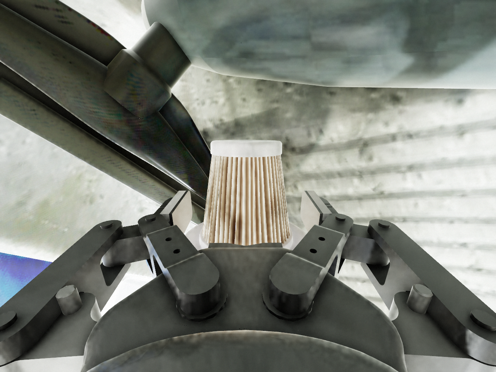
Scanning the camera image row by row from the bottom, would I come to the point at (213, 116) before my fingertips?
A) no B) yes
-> A
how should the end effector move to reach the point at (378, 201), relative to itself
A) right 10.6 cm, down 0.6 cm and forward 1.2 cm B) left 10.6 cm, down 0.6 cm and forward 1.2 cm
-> A
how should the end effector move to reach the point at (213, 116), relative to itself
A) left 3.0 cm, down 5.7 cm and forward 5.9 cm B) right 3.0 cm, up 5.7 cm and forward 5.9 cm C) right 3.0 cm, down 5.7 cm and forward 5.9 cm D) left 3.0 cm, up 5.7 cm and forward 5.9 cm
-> D
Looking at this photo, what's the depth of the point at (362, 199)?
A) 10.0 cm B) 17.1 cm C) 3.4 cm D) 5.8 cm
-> B
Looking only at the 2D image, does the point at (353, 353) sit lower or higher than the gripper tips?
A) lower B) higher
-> A
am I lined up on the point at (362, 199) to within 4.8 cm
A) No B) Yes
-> A
